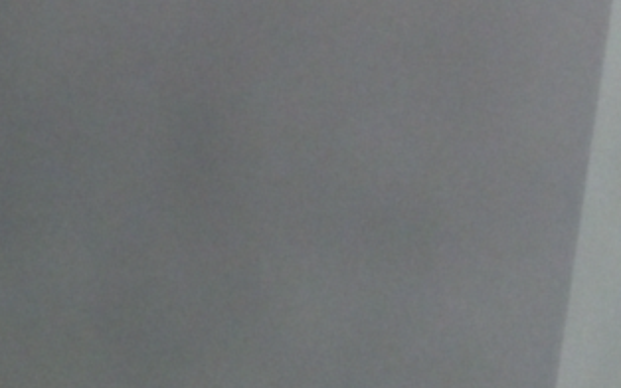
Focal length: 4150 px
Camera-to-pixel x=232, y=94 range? I'd estimate 3.97 metres.
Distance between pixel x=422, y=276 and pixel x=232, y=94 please Around 0.25 metres.
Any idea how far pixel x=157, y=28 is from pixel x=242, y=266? About 0.24 metres.
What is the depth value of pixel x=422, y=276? Depth: 3.96 metres.
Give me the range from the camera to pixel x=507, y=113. Approximately 3.91 metres.
